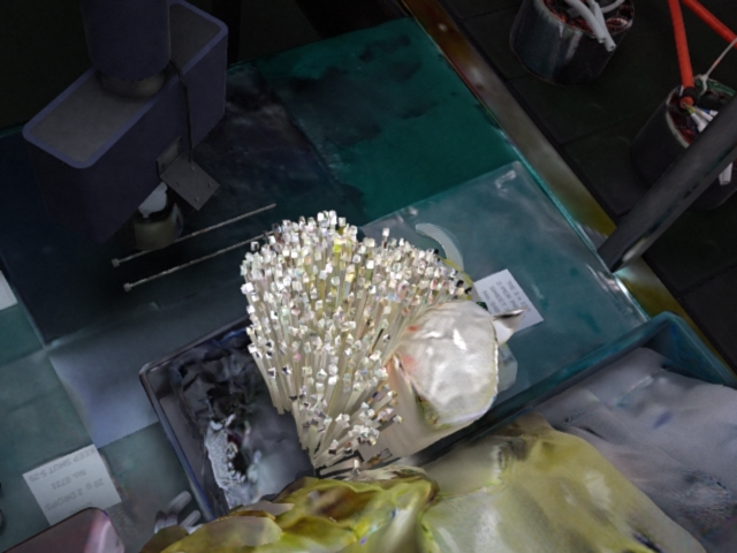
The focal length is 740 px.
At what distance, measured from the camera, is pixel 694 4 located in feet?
2.65

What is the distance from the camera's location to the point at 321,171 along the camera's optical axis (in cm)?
71.9

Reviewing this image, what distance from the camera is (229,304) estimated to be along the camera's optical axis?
0.63 metres

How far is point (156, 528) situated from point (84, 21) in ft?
1.04

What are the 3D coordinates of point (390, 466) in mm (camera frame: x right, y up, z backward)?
(15, -125, -485)

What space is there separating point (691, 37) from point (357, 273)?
0.65 meters

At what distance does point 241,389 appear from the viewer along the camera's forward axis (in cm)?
52.8

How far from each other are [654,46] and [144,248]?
26.95 inches

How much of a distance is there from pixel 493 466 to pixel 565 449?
0.05 m

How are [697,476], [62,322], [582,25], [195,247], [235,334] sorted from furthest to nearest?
[582,25] > [195,247] > [62,322] > [235,334] > [697,476]

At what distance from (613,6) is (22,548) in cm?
74.1

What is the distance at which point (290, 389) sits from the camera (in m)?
0.48

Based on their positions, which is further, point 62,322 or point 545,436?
point 62,322

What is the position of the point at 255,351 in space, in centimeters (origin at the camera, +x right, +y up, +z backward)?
(-7.2, -4.8, -47.0)

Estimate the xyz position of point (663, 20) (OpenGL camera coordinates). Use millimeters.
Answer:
(380, 330, -949)

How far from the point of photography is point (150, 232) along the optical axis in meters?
0.57

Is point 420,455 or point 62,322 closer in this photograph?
point 420,455

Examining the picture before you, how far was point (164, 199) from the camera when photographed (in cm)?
56.9

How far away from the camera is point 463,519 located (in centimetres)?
42.3

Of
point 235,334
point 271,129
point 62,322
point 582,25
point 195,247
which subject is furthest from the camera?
point 582,25

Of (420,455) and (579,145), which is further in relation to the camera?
(579,145)

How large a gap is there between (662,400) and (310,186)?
36.5 centimetres

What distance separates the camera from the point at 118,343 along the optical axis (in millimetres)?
594
